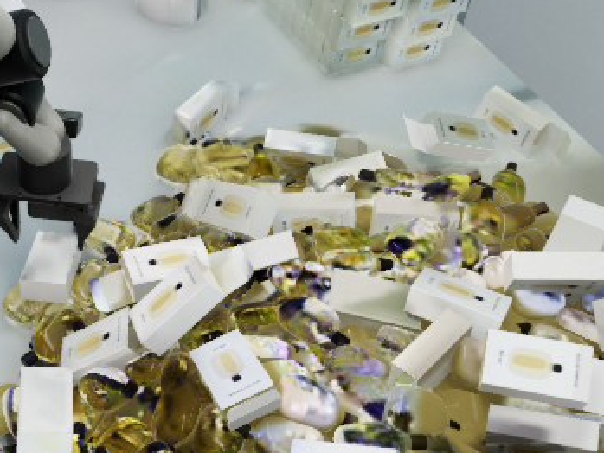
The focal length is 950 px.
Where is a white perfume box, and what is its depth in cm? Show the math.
Position in the image: (59, 256)
Endpoints: (26, 259), (74, 274)
Size in the image = √((74 − 26)² + (274 − 259)²) = 50 px
Actual size ≈ 5.7 cm
Depth = focal length × actual size / size in the image = 950 × 5.7 / 50 = 108.3 cm
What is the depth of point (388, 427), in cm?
83.6
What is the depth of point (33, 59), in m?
0.846
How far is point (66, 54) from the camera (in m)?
1.423
